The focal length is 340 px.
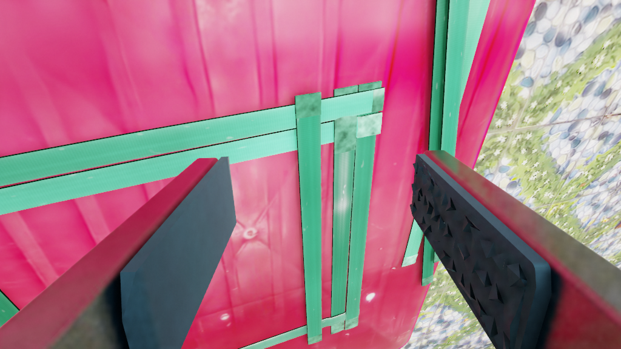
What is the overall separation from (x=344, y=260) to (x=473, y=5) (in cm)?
21.3

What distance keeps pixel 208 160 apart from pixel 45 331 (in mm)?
59

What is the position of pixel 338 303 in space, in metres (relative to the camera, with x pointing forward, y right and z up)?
(0.342, 0.027, -0.129)

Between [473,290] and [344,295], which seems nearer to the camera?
[473,290]

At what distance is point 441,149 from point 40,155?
24.3cm

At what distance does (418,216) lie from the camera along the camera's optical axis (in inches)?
3.55

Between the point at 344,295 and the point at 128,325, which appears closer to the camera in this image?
the point at 128,325

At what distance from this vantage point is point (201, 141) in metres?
0.19

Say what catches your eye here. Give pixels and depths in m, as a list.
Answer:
- green strip [312, 142]: 0.215 m

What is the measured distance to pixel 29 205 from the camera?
0.18 metres

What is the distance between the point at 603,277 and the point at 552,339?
0.033 ft

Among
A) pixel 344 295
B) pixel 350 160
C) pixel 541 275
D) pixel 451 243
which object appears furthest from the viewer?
pixel 344 295

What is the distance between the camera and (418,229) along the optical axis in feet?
1.02

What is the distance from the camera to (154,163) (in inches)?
7.56

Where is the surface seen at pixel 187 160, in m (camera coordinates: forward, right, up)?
(0.198, -0.071, 0.008)

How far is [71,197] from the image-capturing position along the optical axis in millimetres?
187

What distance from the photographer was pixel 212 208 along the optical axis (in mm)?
77

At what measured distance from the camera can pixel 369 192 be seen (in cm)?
26.3
